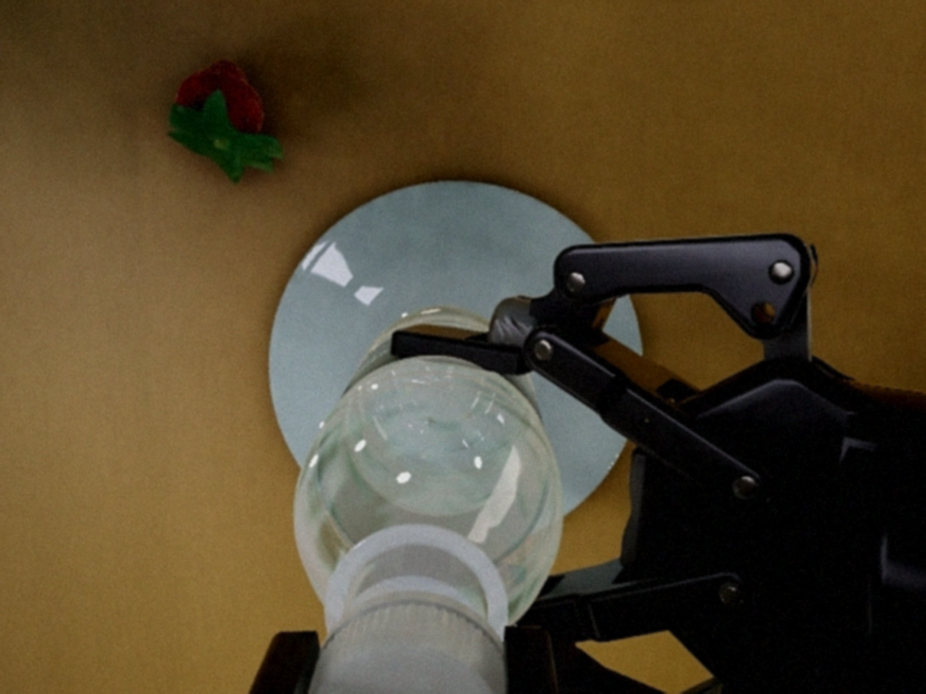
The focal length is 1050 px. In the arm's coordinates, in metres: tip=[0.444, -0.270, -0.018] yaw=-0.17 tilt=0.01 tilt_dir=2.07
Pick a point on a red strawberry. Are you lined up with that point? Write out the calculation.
Red strawberry: at (220, 120)
Going straight down, the gripper lands at: (421, 621)
Error right in the image ≈ -0.088 m
Error up in the image ≈ 0.101 m
Image right, in the arm's axes = (cos(yaw), sin(yaw)) = (cos(-0.17), sin(-0.17)) = (0.986, -0.169)
Image up, in the arm's axes = (-sin(yaw), cos(yaw)) = (0.169, 0.986)
Move = error right × image right + error up × image up = -0.088 × (0.986, -0.169) + 0.101 × (0.169, 0.986) = (-0.070, 0.114) m
New position = tip + move = (0.444, -0.270) + (-0.070, 0.114) = (0.374, -0.156) m
Length of the move = √((-0.070)² + 0.114²) = 0.134 m
Lined up (within 0.02 m)? 0.134 ≥ 0.02, so no
